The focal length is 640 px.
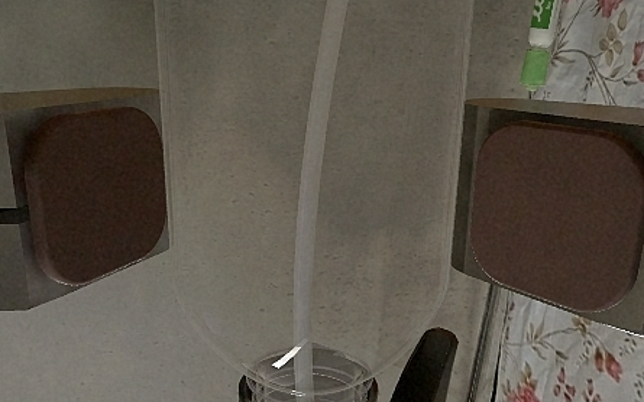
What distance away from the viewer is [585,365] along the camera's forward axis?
3.109 feet

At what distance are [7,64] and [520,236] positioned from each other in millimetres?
954

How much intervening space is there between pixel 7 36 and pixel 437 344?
905 mm

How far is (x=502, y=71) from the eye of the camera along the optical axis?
1123mm

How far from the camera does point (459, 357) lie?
1.29 metres

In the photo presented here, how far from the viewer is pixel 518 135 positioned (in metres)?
0.11

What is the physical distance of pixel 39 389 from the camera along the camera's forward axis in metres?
1.07

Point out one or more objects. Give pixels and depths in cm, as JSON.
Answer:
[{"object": "green marker cap", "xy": [537, 80], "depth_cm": 43.6}]

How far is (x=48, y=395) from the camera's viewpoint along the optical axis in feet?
3.54

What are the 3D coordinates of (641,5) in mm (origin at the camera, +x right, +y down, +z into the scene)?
(401, -244, 824)

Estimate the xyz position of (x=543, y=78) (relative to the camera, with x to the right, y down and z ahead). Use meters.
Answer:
(0.148, -0.081, 0.437)

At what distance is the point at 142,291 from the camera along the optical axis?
3.506 ft

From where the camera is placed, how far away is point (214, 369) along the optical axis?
1149mm
